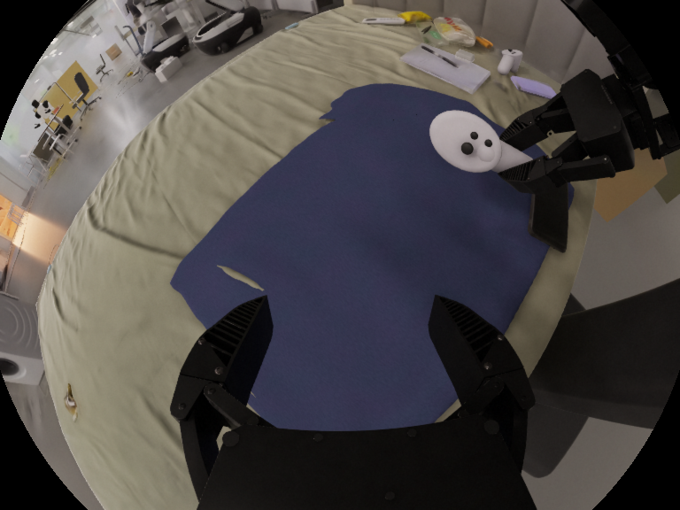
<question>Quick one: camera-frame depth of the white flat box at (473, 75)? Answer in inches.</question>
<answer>17.1 in</answer>
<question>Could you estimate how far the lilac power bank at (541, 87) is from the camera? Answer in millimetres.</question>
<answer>414 mm</answer>
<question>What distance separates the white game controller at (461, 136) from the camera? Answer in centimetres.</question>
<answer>21.1 cm</answer>
